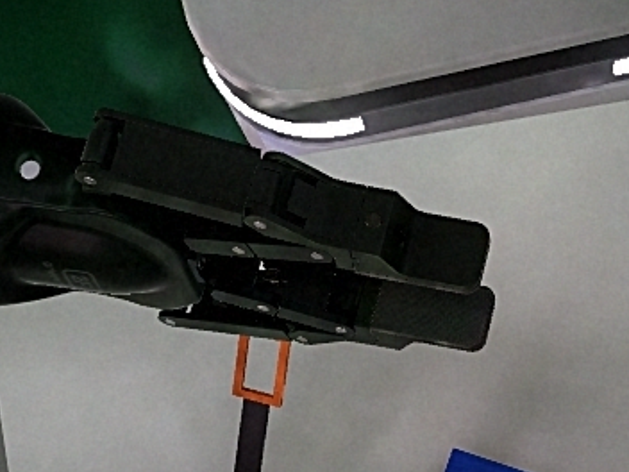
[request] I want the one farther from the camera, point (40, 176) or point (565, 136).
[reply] Point (565, 136).
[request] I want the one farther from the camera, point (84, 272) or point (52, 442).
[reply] Point (52, 442).
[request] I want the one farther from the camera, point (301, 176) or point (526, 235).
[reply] Point (526, 235).
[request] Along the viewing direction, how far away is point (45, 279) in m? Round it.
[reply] Approx. 0.53 m.
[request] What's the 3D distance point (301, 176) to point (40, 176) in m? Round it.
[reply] Approx. 0.08 m.
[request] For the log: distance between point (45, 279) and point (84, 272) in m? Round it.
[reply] Approx. 0.02 m.
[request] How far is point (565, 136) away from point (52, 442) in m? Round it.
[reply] Approx. 0.30 m.
